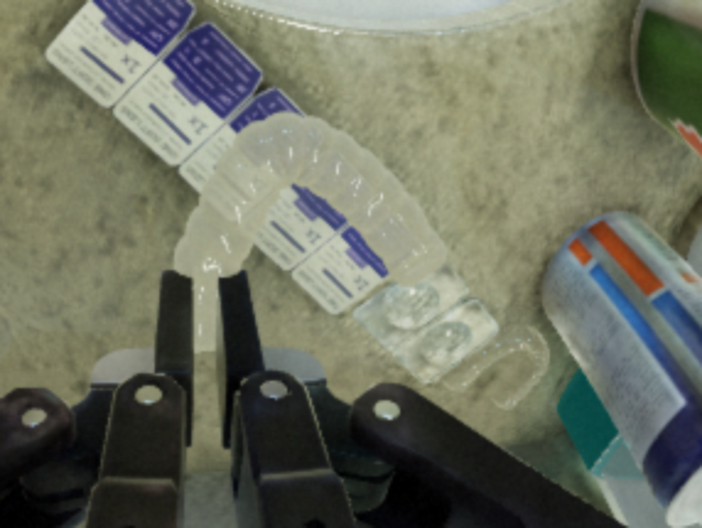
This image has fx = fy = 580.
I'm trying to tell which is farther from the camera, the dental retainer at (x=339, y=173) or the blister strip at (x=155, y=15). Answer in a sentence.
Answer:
Out of the dental retainer at (x=339, y=173) and the blister strip at (x=155, y=15), the one further from the camera is the blister strip.
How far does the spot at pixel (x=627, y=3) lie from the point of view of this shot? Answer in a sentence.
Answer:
The depth of the spot at pixel (x=627, y=3) is 195 mm.
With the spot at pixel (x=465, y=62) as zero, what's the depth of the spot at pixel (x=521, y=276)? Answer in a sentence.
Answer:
Relative to the camera, the spot at pixel (x=521, y=276) is deeper than the spot at pixel (x=465, y=62) by 63 mm.
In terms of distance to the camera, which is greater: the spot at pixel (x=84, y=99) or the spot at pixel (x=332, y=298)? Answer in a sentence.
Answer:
Comparing how far the spot at pixel (x=84, y=99) and the spot at pixel (x=332, y=298) are from the camera, the farther is the spot at pixel (x=332, y=298).
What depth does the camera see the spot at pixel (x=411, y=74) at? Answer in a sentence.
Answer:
The spot at pixel (x=411, y=74) appears at a camera distance of 193 mm.
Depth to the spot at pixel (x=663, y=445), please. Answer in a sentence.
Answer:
Seen from the camera, the spot at pixel (x=663, y=445) lies at a depth of 176 mm.
